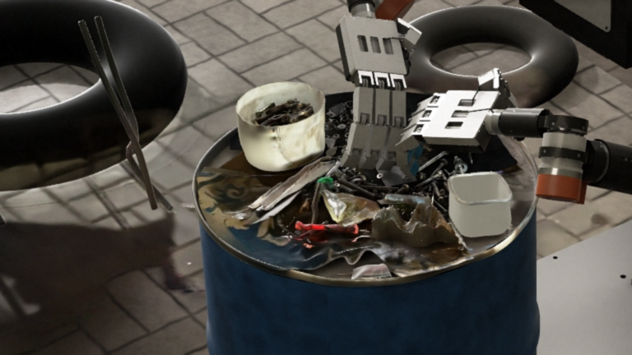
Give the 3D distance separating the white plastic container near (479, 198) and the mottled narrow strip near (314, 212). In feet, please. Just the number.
0.9
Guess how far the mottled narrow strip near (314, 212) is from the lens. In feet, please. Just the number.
12.9
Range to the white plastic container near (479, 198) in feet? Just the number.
12.8
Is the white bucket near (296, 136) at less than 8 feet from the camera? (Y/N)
N
